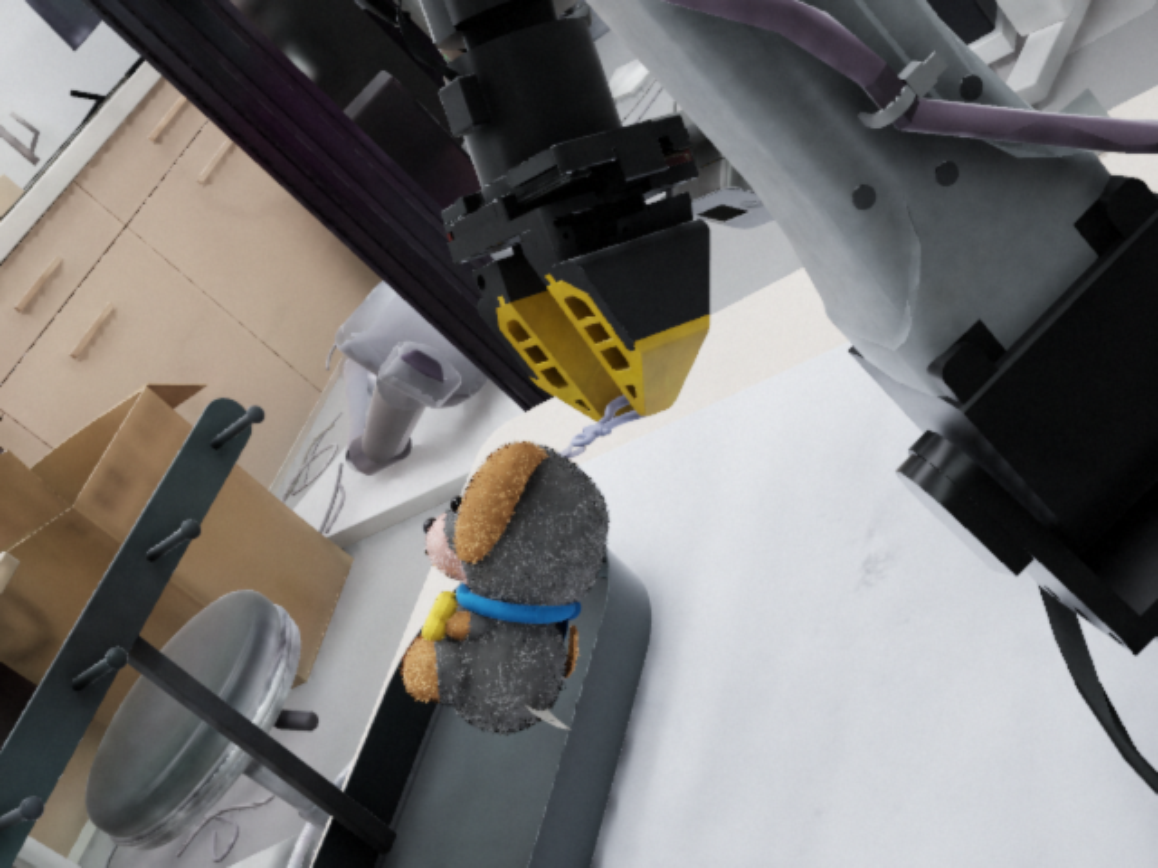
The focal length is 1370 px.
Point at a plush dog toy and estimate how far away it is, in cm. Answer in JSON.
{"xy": [534, 541], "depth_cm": 47.4}
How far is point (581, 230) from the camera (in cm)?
48.3
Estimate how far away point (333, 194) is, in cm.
153.2
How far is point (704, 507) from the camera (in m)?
0.669
